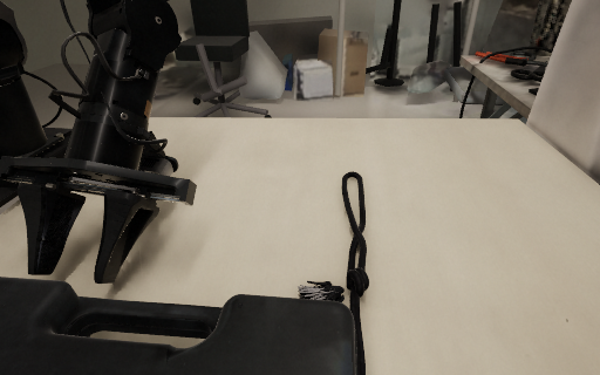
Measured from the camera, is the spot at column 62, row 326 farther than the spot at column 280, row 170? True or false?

false

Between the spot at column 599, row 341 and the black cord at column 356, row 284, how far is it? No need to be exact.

18 centimetres

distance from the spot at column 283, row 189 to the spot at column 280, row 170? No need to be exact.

5 centimetres

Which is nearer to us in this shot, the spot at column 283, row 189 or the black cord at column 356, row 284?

the black cord at column 356, row 284

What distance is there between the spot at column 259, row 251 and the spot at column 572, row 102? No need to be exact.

48 centimetres

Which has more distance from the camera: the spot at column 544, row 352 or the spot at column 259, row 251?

the spot at column 259, row 251

